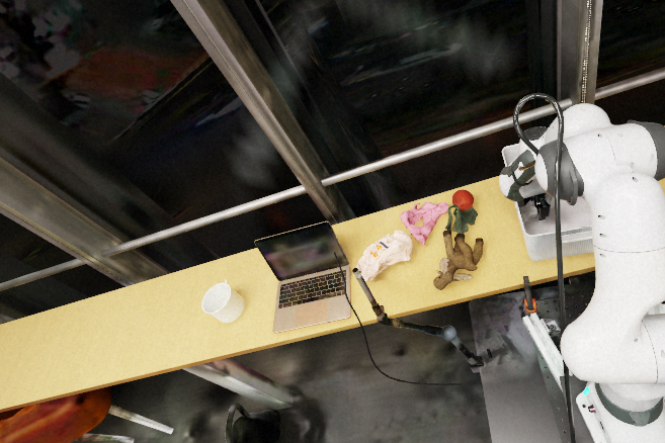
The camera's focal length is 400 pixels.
Work out how far the pink cloth at pixel (432, 212) is from the camera's viewpoint. (in feet)
5.0 feet
Could you tell me how far apart the red toy radish at pixel (467, 211) and the white container at pixel (224, 307) really are? (in feet)
3.2 feet
Could you tell me whether the white container at pixel (224, 307) would fit into a gap 0.2 feet wide?
no
How far off is the peach shirt from whoever took this picture? (in feet)
4.6 feet
